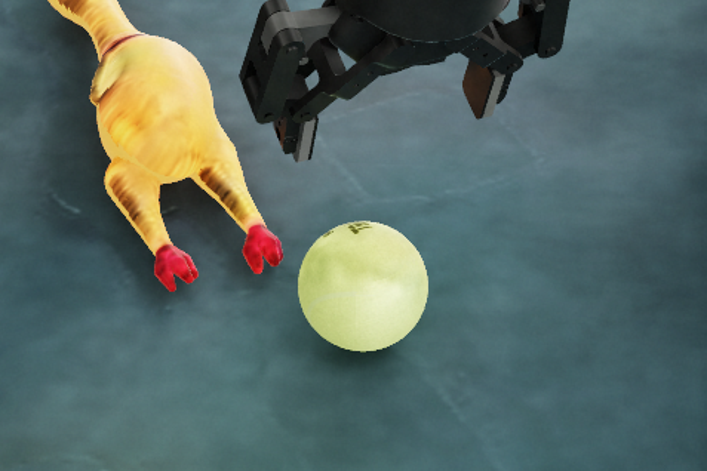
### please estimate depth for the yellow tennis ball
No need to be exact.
~93 cm

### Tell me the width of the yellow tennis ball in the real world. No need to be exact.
~7 cm

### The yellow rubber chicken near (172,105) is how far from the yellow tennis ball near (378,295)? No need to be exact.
~19 cm

